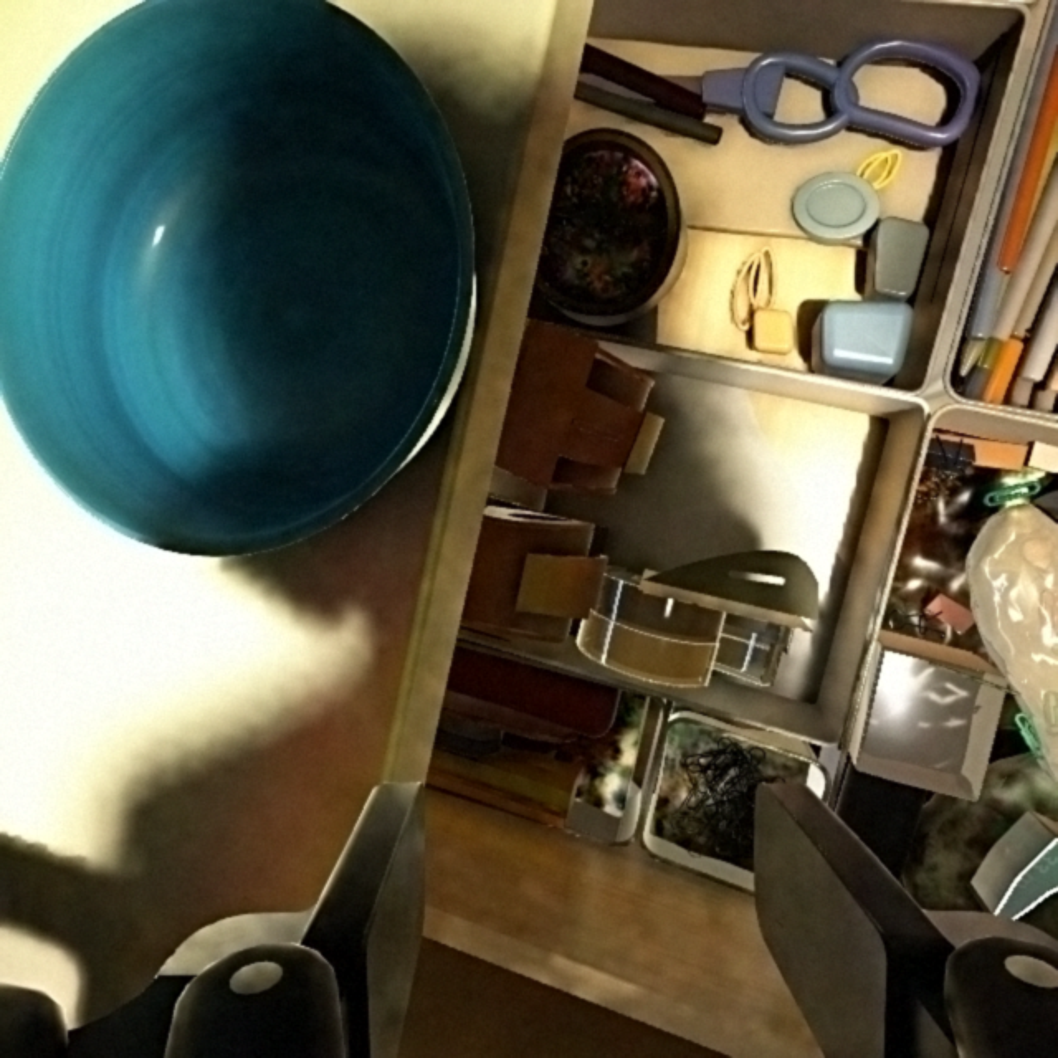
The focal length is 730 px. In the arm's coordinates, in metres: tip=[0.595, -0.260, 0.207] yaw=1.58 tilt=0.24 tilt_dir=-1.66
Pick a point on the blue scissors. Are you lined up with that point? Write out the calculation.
Blue scissors: at (744, 93)
Going straight down, the gripper lands at: (666, 606)
Error right in the picture ≈ 0.032 m
Error up in the picture ≈ 0.231 m
Picture right, in the arm's axes = (cos(yaw), sin(yaw)) = (cos(1.58), sin(1.58)) = (-0.009, 1.000)
Picture up, in the arm's axes = (-sin(yaw), cos(yaw)) = (-1.000, -0.009)
Move = error right * picture right + error up * picture up = 0.032 * (-0.009, 1.000) + 0.231 * (-1.000, -0.009) = (-0.231, 0.030) m
Target = tip + move = (0.595, -0.260) + (-0.231, 0.030) = (0.364, -0.230) m
Length of the move = sqrt((-0.231)^2 + 0.030^2) = 0.233 m
Lined up (within 0.02 m)? 0.233 >= 0.02, so no
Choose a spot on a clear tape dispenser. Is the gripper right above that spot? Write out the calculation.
Clear tape dispenser: at (693, 614)
Going straight down, the gripper lands at: (666, 606)
Error right in the picture ≈ 0.012 m
Error up in the picture ≈ -0.004 m
Picture right, in the arm's axes = (cos(yaw), sin(yaw)) = (cos(1.58), sin(1.58)) = (-0.009, 1.000)
Picture up, in the arm's axes = (-sin(yaw), cos(yaw)) = (-1.000, -0.009)
Move = error right * picture right + error up * picture up = 0.012 * (-0.009, 1.000) + (-0.004) * (-1.000, -0.009) = (0.004, 0.012) m
Target = tip + move = (0.595, -0.260) + (0.004, 0.012) = (0.599, -0.248) m
Length of the move = sqrt(0.004^2 + 0.012^2) = 0.013 m
Lined up (within 0.02 m)? 0.013 < 0.02, so yes
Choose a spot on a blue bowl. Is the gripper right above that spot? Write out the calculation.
Blue bowl: at (195, 255)
Going straight down, the gripper lands at: (666, 606)
Error right in the picture ≈ -0.116 m
Error up in the picture ≈ 0.113 m
Picture right, in the arm's axes = (cos(yaw), sin(yaw)) = (cos(1.58), sin(1.58)) = (-0.009, 1.000)
Picture up, in the arm's axes = (-sin(yaw), cos(yaw)) = (-1.000, -0.009)
Move = error right * picture right + error up * picture up = -0.116 * (-0.009, 1.000) + 0.113 * (-1.000, -0.009) = (-0.112, -0.117) m
Target = tip + move = (0.595, -0.260) + (-0.112, -0.117) = (0.483, -0.377) m
Length of the move = sqrt((-0.112)^2 + (-0.117)^2) = 0.162 m
Lined up (within 0.02 m)? 0.162 >= 0.02, so no
